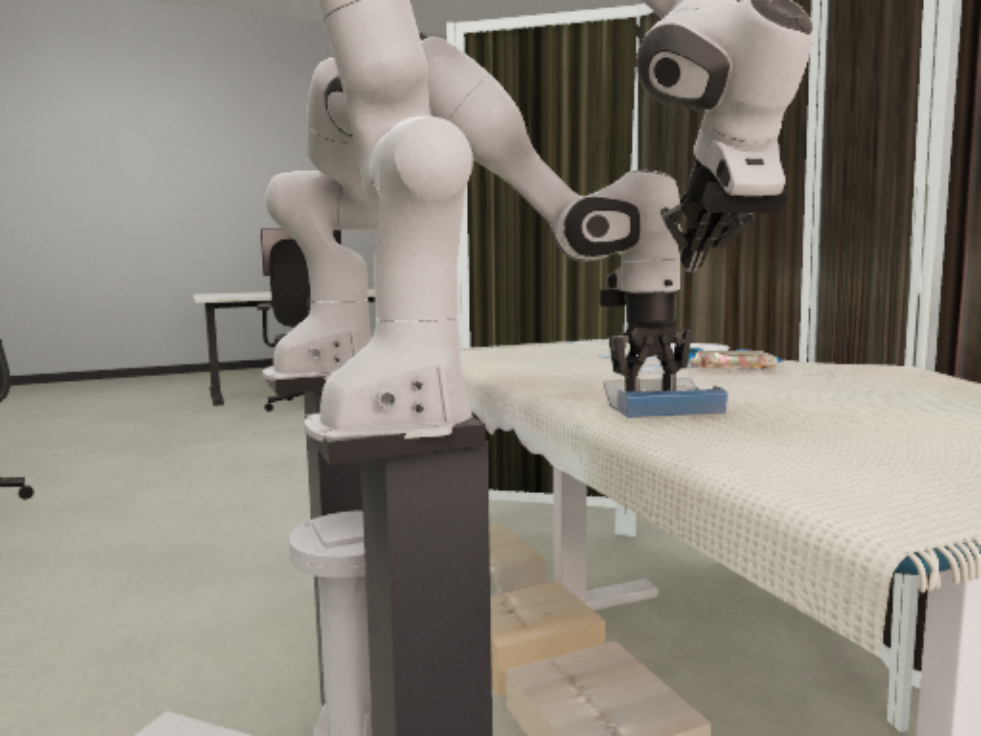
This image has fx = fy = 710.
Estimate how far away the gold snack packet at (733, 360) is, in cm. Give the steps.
True span ≈ 17.4 cm
Opposite edges: (689, 360), (777, 360)
Apparent span = 777 - 689 = 88 px
Depth = focal length * true span / apparent span = 710 * 17.4 / 88 = 140.4 cm
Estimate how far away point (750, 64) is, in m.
0.748
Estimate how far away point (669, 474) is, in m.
0.835
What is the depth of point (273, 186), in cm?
130.8
